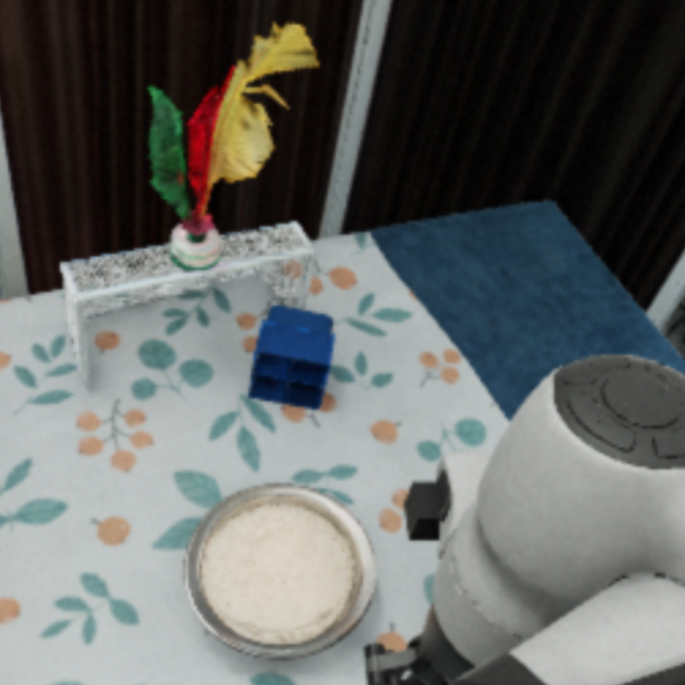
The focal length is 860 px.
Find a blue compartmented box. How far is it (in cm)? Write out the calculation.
Location: (293, 356)
Opposite edges: (283, 403), (302, 308)
Size in pixels = √((302 − 283)² + (403 − 308)²) = 97 px
Physical size ≈ 8.4 cm
Depth = focal length × physical size / size in pixels = 860 × 8.4 / 97 = 74.5 cm
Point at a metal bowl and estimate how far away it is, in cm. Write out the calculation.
Location: (331, 508)
Opposite edges: (183, 571), (375, 571)
Size in pixels = 375 − 183 = 192 px
Physical size ≈ 13.5 cm
Depth = focal length × physical size / size in pixels = 860 × 13.5 / 192 = 60.5 cm
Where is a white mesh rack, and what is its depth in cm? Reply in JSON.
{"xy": [178, 277], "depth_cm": 65.3}
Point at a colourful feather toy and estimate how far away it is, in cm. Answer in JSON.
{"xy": [244, 135], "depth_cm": 58.9}
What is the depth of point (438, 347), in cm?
83.4
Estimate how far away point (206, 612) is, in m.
0.576
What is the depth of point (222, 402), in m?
0.735
